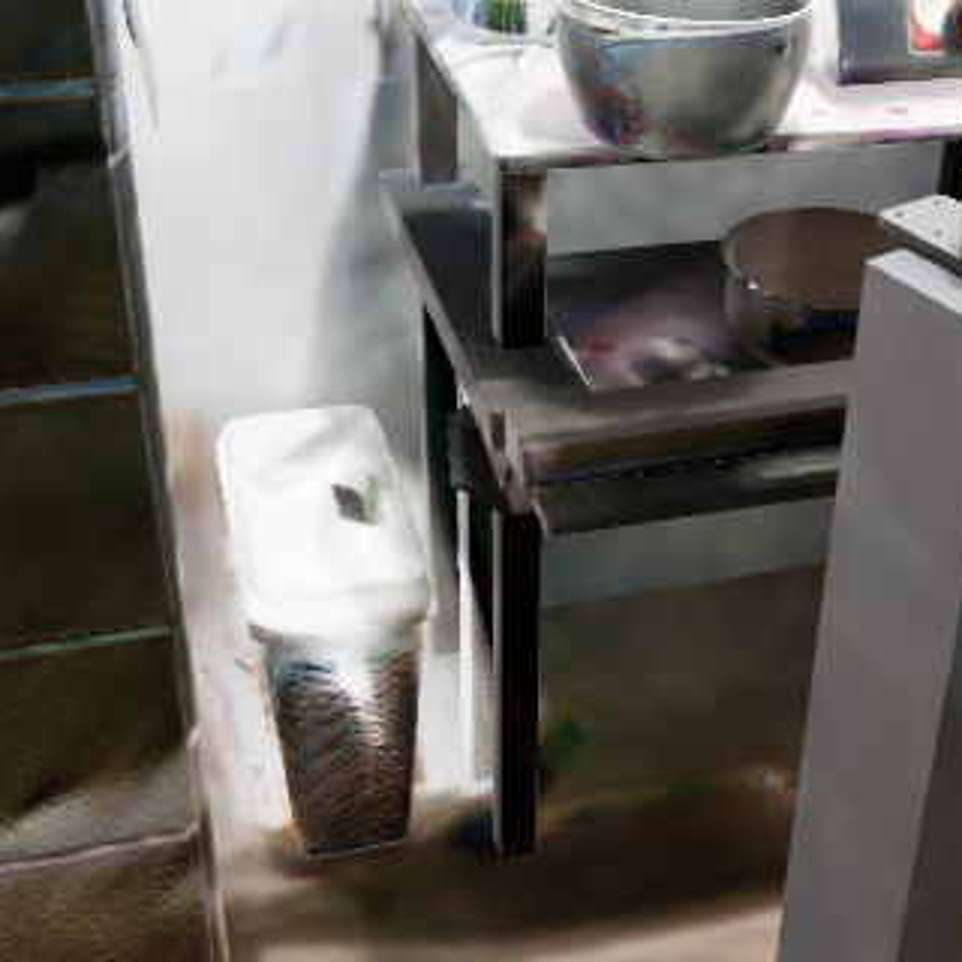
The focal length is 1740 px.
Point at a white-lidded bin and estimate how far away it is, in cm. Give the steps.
Pixel: (305, 482)
Opposite edges: (306, 409), (381, 844)
Size in the image = √((381 - 306)² + (844 - 409)²) = 441 px
True size ≈ 47.0 cm
Distance from the camera = focal length × true size / size in the image = 1740 × 47.0 / 441 = 185.4 cm
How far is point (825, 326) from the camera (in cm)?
167.6
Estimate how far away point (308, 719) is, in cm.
170.9
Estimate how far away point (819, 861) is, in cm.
154.4
